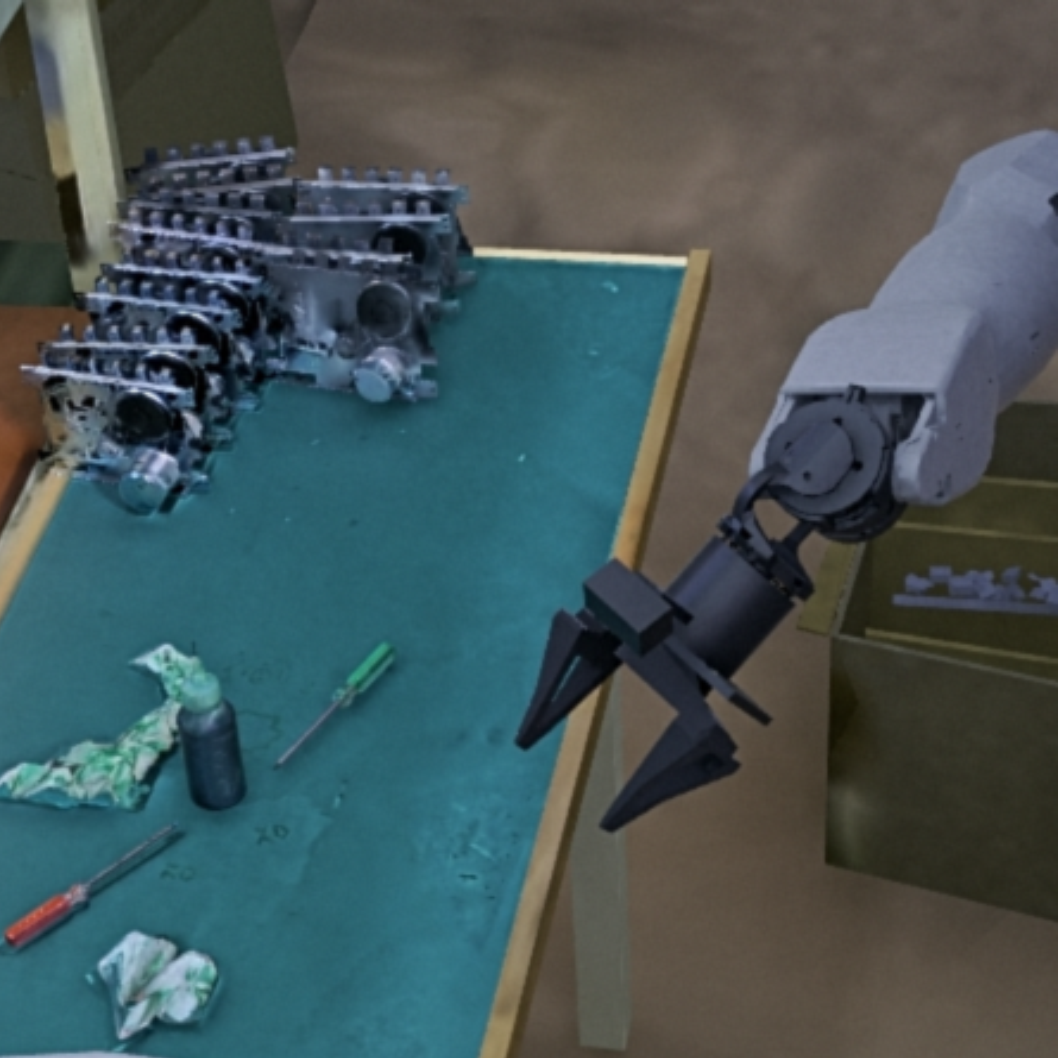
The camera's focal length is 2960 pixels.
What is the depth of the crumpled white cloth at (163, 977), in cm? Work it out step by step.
Actual size: about 6.0 cm
Edges: (109, 989), (215, 967)
Apparent size = sqrt((215 - 109)^2 + (989 - 967)^2) = 108 px
Depth = focal length * actual size / apparent size = 2960 * 6.0 / 108 = 164.4 cm
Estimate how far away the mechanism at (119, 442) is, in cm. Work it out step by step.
Actual size: about 10.0 cm
Edges: (101, 359), (133, 508)
Apparent size = sqrt((133 - 101)^2 + (508 - 359)^2) = 152 px
Depth = focal length * actual size / apparent size = 2960 * 10.0 / 152 = 194.7 cm
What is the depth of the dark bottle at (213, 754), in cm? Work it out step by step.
Actual size: about 3.4 cm
Edges: (183, 760), (242, 750)
Apparent size = sqrt((242 - 183)^2 + (760 - 750)^2) = 60 px
Depth = focal length * actual size / apparent size = 2960 * 3.4 / 60 = 167.7 cm
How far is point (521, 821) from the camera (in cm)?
170.6
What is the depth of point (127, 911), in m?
1.683
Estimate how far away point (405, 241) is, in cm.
204.7
